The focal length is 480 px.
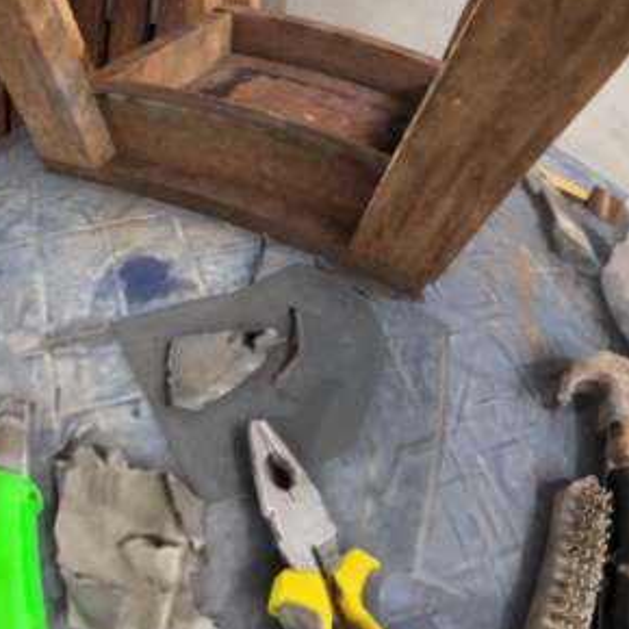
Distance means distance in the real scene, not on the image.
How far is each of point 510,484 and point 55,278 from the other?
266 mm

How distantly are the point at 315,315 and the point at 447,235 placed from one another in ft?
0.267

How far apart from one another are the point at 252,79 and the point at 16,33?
0.743 ft

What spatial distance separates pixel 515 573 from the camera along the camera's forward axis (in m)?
0.190

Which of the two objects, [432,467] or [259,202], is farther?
[259,202]

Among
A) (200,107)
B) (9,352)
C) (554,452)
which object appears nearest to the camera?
(9,352)

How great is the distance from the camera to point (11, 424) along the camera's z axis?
0.558 feet

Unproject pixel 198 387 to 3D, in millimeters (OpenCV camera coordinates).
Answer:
(-52, 32, 209)

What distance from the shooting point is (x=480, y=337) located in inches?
11.13

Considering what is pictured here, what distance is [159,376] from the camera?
212 mm

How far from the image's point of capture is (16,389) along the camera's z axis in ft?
0.633

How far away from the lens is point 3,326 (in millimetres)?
215

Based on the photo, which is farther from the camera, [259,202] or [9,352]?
[259,202]

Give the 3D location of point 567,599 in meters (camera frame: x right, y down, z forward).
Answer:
(0.122, 0.116, 0.172)

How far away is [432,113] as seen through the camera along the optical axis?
191mm

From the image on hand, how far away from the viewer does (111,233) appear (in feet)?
0.900

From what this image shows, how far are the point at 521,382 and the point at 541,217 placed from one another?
0.213 metres

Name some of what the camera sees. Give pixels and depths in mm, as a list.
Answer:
- dark grey sheet (328, 376): 233 mm
- crumpled grey-beige scrap (118, 584): 146 mm
